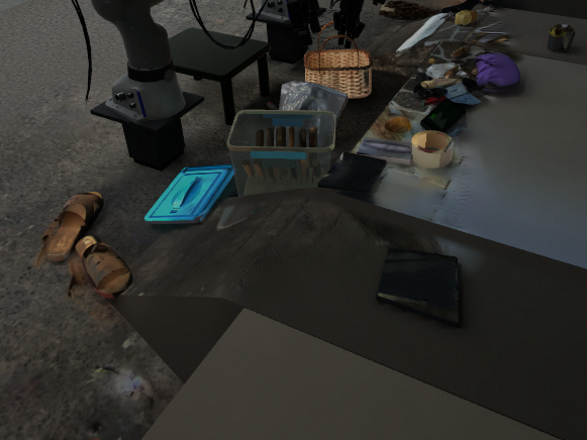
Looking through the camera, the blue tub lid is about 154 centimetres away.
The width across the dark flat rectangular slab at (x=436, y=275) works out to 14 centimetres.
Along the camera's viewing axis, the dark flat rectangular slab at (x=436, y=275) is 106 centimetres out.
